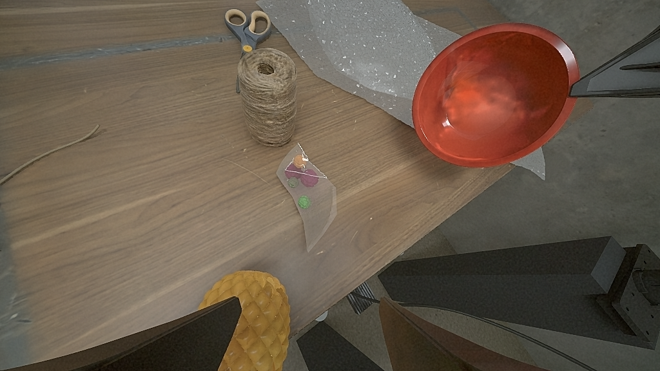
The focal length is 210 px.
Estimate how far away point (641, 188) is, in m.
0.658
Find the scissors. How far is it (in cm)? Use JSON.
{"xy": [242, 35], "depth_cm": 37.7}
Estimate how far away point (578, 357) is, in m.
1.001
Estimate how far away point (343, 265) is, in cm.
28.0
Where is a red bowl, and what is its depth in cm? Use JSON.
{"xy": [498, 80], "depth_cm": 28.9}
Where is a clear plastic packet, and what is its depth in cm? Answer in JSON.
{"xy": [301, 180], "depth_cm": 26.5}
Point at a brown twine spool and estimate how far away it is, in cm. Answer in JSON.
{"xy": [265, 78], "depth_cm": 22.6}
